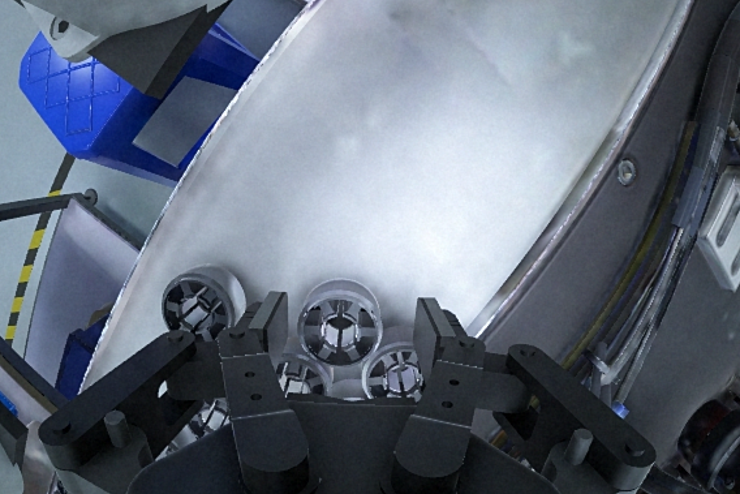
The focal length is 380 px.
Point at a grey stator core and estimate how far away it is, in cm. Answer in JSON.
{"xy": [309, 331], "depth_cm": 15.7}
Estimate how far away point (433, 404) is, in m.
0.074
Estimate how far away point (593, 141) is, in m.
0.159
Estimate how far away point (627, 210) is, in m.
0.150
